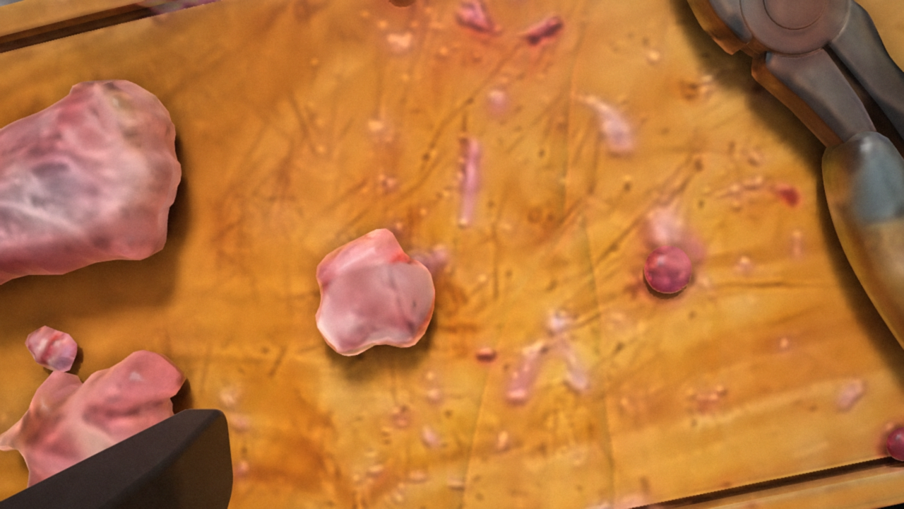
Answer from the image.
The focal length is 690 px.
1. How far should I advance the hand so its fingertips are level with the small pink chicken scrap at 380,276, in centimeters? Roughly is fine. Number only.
9
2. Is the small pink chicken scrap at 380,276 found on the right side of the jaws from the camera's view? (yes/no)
no
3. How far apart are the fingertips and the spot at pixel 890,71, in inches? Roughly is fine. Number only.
5
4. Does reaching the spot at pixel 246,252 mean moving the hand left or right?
left
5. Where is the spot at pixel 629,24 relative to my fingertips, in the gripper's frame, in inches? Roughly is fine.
1 to the right; 2 up; 5 forward
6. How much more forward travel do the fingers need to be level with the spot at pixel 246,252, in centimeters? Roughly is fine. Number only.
11
